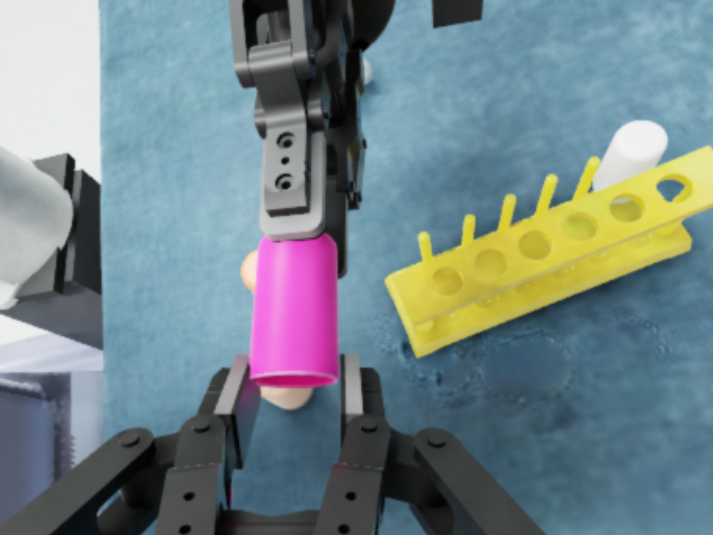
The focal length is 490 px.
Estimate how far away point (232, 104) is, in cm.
53.9
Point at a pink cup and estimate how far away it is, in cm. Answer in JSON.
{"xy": [288, 266], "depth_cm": 16.6}
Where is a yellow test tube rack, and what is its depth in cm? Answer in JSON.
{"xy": [596, 243], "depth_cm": 32.1}
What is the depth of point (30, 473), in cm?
57.9
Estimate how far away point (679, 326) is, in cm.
37.8
